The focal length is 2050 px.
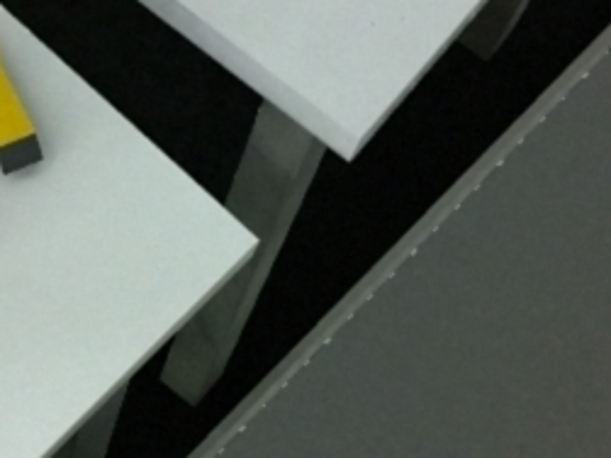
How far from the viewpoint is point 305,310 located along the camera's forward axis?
1.936m

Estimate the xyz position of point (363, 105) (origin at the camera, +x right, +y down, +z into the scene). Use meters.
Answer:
(0.033, -0.070, 1.184)

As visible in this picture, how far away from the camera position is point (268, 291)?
193.7 cm

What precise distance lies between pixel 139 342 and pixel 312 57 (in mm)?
203

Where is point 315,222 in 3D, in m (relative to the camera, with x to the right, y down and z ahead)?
(0.009, -0.006, 1.970)

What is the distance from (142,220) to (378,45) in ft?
0.590

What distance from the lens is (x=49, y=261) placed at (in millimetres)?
1114

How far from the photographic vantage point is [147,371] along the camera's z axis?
1.887 meters

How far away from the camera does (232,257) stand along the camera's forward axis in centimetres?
113.4

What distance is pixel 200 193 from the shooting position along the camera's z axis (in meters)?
1.144

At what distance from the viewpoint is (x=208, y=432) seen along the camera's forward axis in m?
1.876

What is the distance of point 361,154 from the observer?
200.5 centimetres

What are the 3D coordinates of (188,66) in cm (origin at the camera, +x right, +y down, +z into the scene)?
(-11.4, -15.8, 200.7)

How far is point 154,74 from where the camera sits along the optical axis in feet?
6.555
